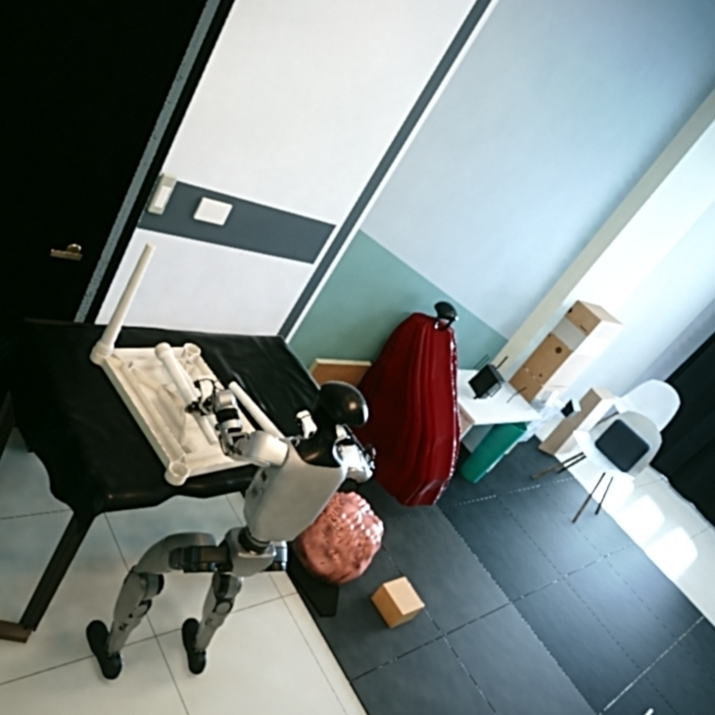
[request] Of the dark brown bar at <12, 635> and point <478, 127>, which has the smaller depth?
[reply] the dark brown bar at <12, 635>
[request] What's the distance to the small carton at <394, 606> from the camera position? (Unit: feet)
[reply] 9 feet
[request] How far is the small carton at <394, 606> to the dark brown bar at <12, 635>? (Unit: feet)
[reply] 5 feet
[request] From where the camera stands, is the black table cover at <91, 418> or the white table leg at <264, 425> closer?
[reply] the black table cover
